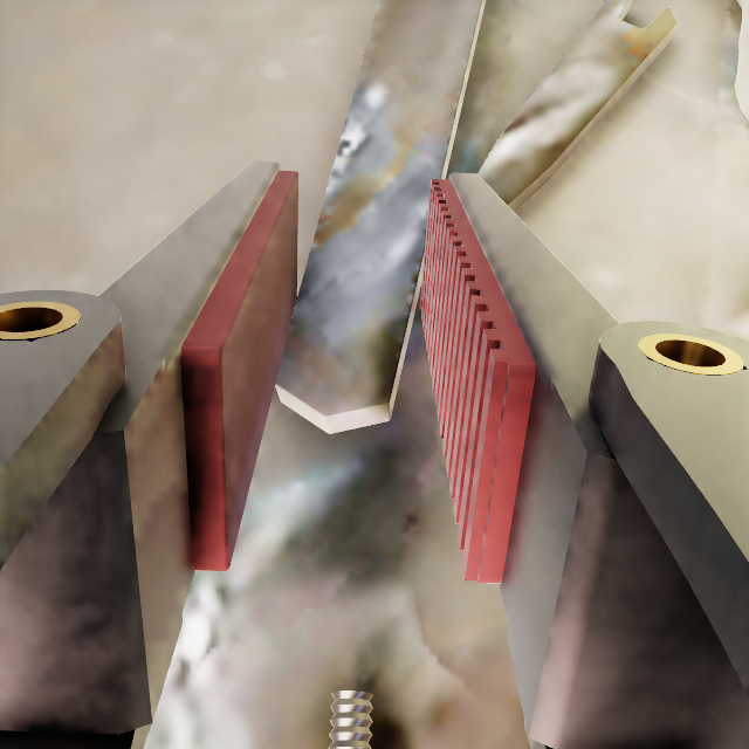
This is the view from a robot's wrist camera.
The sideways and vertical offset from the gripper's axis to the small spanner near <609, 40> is 52 millimetres right and 28 millimetres up.
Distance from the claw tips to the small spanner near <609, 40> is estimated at 81 millimetres.
